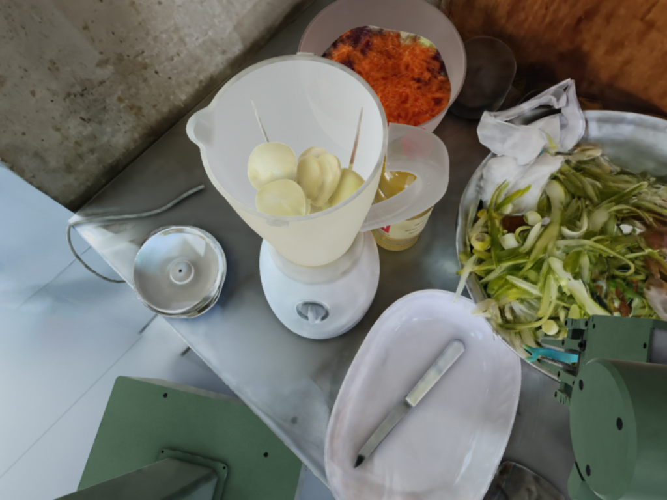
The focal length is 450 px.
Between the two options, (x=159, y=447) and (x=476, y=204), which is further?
(x=159, y=447)

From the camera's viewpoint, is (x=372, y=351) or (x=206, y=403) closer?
(x=372, y=351)

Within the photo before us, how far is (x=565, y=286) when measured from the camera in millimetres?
574

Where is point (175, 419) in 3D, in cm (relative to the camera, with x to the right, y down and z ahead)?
(-41.2, 44.3, 118.6)

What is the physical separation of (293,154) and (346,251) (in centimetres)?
13.4

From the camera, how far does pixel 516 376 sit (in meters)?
0.62

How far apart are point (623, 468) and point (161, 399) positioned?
4.005ft

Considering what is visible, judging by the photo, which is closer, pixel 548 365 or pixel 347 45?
pixel 548 365

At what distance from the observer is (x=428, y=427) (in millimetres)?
651

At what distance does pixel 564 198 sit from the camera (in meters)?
0.64

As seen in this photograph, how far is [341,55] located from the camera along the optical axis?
2.467 feet

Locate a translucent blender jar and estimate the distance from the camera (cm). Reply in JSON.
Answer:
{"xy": [298, 97], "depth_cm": 41.9}

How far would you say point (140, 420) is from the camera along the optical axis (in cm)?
118.8

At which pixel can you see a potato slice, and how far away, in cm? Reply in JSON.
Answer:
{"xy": [327, 165], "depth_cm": 44.5}

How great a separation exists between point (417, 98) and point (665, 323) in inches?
20.79

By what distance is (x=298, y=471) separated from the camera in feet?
3.74

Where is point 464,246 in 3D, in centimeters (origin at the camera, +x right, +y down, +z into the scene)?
(18.4, -0.5, 63.6)

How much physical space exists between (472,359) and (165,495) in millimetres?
621

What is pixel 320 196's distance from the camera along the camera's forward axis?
44.8cm

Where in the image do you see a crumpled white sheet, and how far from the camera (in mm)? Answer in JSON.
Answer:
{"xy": [515, 163], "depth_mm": 647}
